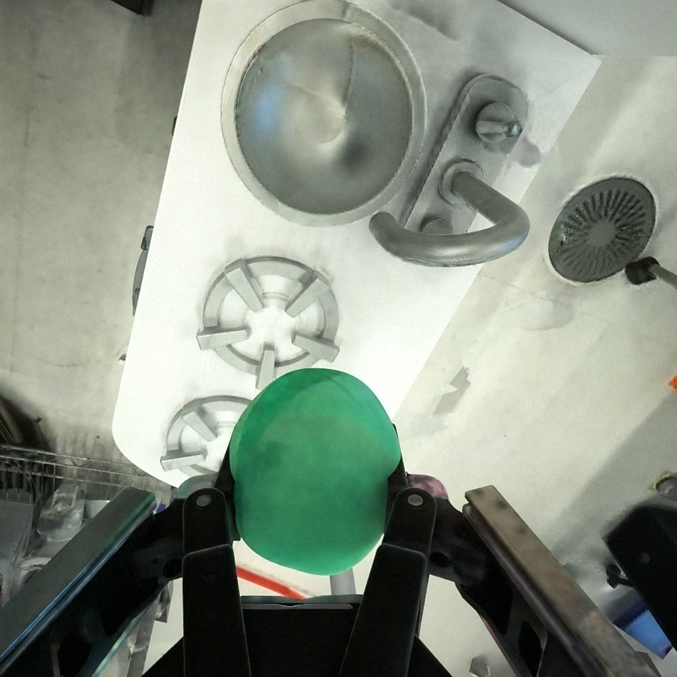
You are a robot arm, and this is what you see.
Question: What is the direct line distance between the green rounded toy at [340, 462] and the toy tap knob at [492, 128]? Measure in centimetres. Roughly is fine.
Answer: 30 centimetres.

Question: How much extra distance from the camera does the spot at [545, 202] have compared with the spot at [395, 194]? Measure in centimetres. Roughly is fine.
Answer: 49 centimetres.

Question: How far away from the viewer does the toy tap knob at [492, 128] sit? Measure in centimetres. Roughly is fine.
Answer: 33 centimetres.

